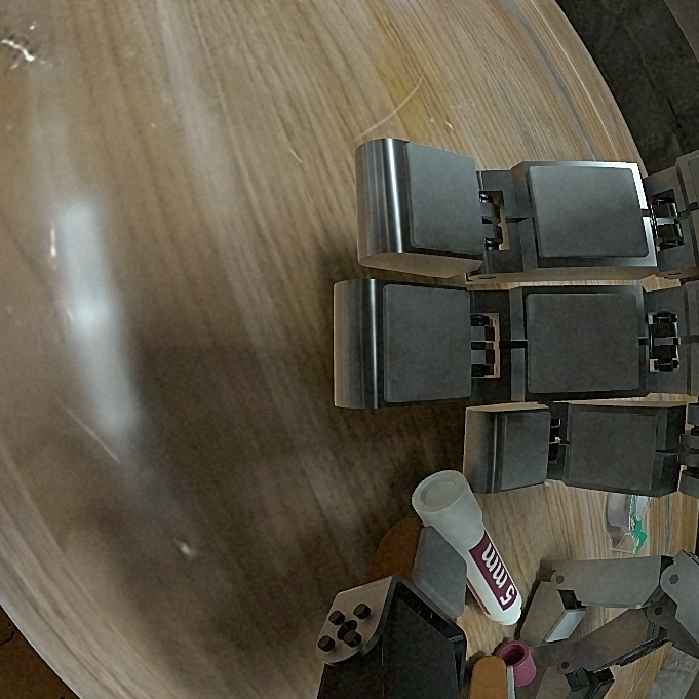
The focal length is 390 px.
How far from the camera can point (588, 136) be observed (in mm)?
288

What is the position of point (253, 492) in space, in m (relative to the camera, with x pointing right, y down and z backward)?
(-0.028, 0.042, -0.107)

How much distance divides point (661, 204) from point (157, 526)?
0.571 ft

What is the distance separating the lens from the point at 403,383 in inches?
3.32

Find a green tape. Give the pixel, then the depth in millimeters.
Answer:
(627,527), 205 millimeters

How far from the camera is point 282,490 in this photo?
0.366ft

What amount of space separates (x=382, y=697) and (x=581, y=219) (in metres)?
0.119

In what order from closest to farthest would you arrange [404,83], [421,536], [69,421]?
[69,421] < [421,536] < [404,83]

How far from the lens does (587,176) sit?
0.084 metres

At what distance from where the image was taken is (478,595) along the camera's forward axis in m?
0.125

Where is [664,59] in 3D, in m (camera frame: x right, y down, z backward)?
(0.465, -0.432, -0.322)

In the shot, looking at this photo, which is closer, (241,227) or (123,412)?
(123,412)

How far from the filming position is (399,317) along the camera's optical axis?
8.5 cm

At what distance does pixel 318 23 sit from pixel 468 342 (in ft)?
0.531

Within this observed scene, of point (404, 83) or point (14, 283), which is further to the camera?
point (404, 83)

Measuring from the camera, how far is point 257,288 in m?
0.114

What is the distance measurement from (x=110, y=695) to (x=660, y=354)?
0.200 metres

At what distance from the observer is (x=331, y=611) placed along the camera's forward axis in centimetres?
8.7
